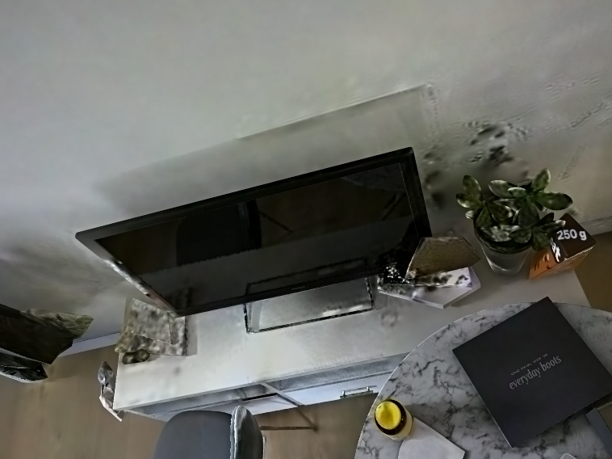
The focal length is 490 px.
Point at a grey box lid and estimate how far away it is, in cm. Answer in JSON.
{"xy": [507, 368], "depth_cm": 128.1}
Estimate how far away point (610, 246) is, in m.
2.10
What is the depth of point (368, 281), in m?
1.69
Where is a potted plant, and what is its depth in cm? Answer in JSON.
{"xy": [513, 212], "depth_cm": 125.1}
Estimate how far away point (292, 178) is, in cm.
127.2
